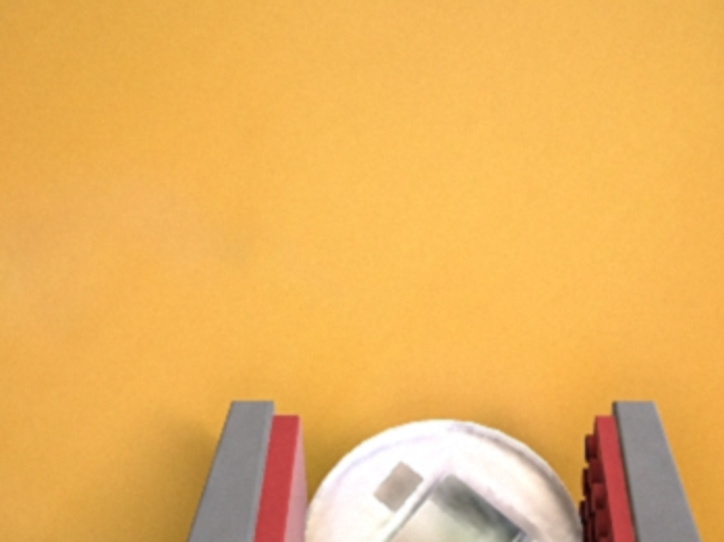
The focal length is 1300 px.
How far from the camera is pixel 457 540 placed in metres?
0.163

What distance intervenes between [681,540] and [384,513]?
3.7 cm

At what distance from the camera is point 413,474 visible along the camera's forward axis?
14.7 cm

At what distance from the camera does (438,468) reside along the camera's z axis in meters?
0.149

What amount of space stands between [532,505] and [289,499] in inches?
1.17

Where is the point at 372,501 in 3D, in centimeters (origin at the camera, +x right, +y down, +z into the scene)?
(0.1, 2.6, 14.8)

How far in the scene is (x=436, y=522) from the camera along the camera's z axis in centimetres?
16.3

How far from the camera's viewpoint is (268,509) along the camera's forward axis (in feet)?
0.435

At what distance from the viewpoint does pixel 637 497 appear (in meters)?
0.130

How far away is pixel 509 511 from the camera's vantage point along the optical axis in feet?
0.487

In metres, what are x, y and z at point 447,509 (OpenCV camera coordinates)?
(0.011, 0.030, 0.162)

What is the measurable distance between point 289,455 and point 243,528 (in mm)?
12

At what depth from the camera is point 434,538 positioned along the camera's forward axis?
16.3cm

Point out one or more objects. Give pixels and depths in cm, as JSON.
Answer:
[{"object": "small round whitish disc", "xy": [403, 538], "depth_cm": 16.3}]
